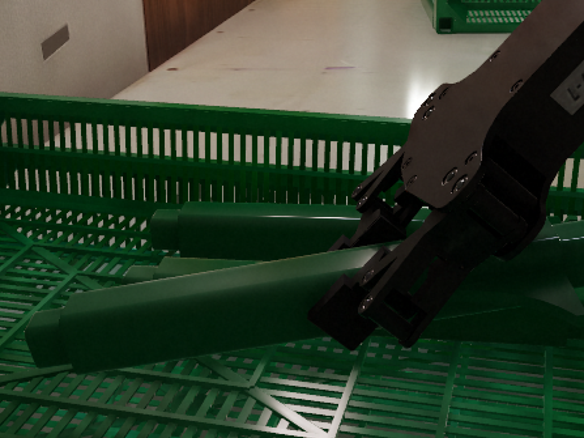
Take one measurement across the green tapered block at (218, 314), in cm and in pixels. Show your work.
Physical span ≈ 2.8 cm
Endpoints: (211, 270), (225, 352)
Span in the image = √((225 - 211)² + (352 - 270)²) = 83 px
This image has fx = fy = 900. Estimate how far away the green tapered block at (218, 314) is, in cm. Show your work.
Distance from the camera = focal length × physical span / span in the image = 900 × 2.8 / 83 = 30.4 cm
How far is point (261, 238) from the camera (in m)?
0.410
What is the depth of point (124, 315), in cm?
29.1
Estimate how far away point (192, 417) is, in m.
0.309
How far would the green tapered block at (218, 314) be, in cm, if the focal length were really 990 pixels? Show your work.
Distance from the camera = focal length × physical span / span in the image = 990 × 2.8 / 83 = 33.4 cm
